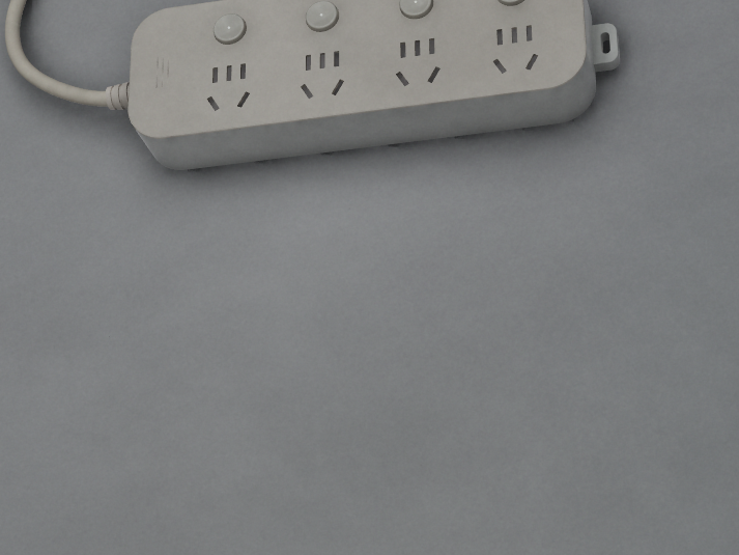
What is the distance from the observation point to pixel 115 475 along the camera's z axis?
84.4cm

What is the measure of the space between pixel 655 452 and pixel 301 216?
0.632ft

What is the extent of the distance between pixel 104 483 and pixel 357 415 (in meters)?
0.111

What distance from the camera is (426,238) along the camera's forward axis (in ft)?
2.819

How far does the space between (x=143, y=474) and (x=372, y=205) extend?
151mm

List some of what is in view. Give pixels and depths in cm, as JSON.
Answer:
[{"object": "white power strip", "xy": [403, 68], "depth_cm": 86.1}]

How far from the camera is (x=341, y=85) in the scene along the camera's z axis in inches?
34.16

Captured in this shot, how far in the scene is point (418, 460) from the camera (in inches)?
32.06

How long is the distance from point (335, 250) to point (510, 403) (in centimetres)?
10.8

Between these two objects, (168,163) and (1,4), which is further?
(1,4)

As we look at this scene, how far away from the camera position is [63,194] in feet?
2.999

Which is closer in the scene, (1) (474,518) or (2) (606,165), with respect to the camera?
(1) (474,518)

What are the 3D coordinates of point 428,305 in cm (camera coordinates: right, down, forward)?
(2.5, 1.2, 84.5)

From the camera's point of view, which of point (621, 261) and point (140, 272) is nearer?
point (621, 261)

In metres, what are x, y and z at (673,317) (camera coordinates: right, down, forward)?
(0.123, 0.016, 0.816)

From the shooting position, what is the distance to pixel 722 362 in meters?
0.802

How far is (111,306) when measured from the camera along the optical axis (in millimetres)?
882

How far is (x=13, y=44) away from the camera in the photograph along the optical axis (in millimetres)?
941
